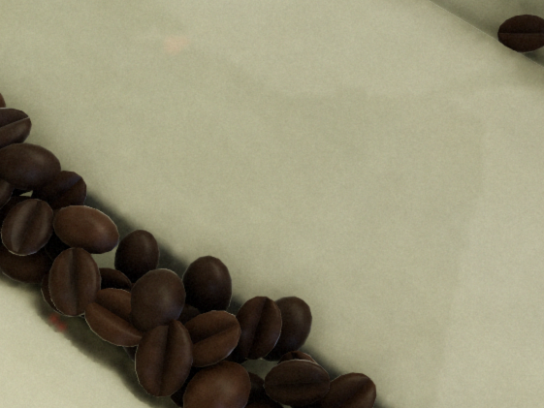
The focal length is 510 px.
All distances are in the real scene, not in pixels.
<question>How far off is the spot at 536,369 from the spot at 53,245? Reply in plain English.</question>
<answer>It comes to 3.2 inches.</answer>
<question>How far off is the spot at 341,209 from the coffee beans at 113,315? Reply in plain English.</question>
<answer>It comes to 1.7 inches.</answer>
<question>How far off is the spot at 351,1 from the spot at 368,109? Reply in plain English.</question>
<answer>It comes to 1.0 inches.</answer>
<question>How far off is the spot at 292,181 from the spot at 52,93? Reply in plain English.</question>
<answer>It comes to 1.9 inches.</answer>
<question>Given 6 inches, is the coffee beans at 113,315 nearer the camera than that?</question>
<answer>yes</answer>
